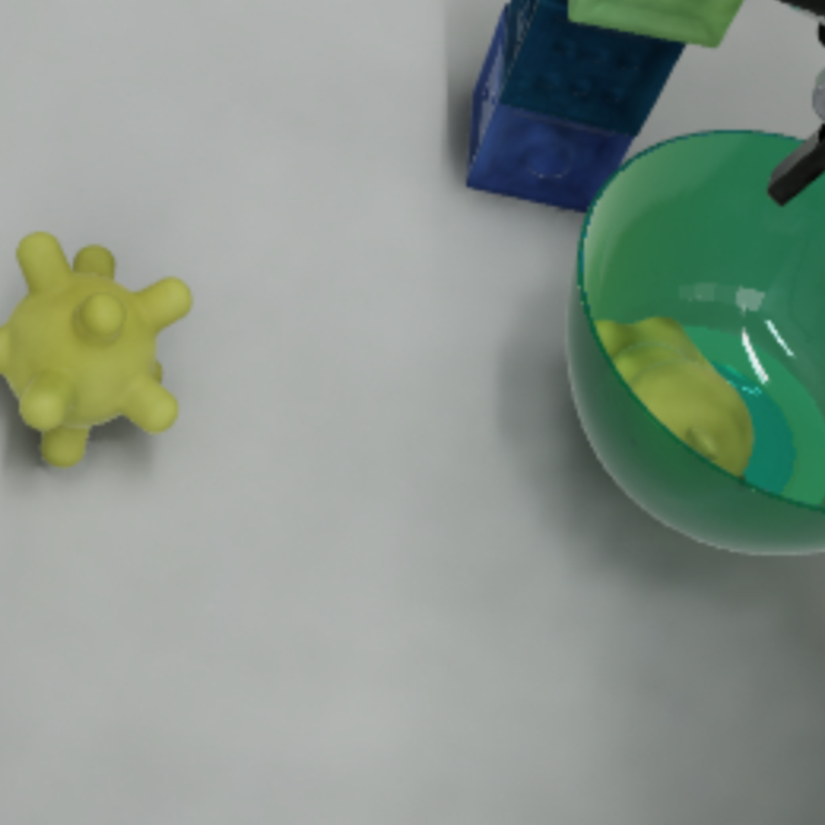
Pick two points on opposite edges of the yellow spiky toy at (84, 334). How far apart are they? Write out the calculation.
Real size ≈ 6.2 cm
Edges: (41, 439), (114, 263)
Size in pixels = √((114 − 41)² + (439 − 263)²) = 191 px
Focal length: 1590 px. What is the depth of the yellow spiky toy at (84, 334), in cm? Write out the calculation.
Distance from the camera = focal length × real size ÷ size in pixels = 1590 × 6.2 ÷ 191 = 51.6 cm
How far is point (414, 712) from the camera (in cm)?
49.4
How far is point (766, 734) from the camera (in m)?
0.511
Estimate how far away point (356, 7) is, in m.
0.682
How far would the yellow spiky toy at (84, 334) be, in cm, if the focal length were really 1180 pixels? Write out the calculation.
Distance from the camera = focal length × real size ÷ size in pixels = 1180 × 6.2 ÷ 191 = 38.3 cm
